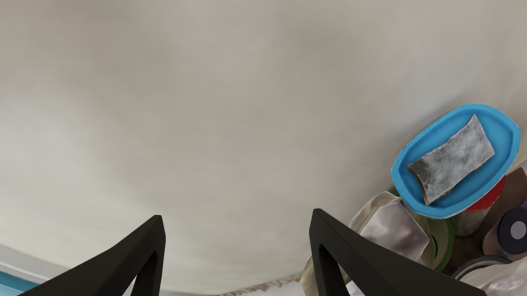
The forward distance from the fingertips along the approach axis to the surface at <326, 25> is 12.0cm.
From the end effector fingertips to the surface at <476, 143> it is 28.3cm.
According to the wrist camera, the surface at <326, 25> sits relative to the claw's center line at 7.1cm up.
